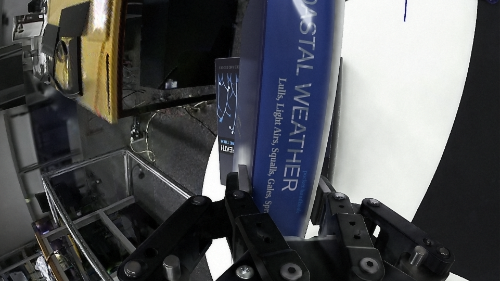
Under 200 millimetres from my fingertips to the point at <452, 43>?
No
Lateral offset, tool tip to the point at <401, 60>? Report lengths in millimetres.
202 millimetres to the right
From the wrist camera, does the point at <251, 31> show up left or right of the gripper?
Left
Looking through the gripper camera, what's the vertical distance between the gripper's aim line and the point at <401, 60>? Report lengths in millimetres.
98 millimetres up
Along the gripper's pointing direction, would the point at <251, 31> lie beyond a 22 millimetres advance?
Yes
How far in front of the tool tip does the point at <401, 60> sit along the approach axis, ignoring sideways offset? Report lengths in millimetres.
146 millimetres
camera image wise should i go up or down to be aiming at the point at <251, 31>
Up
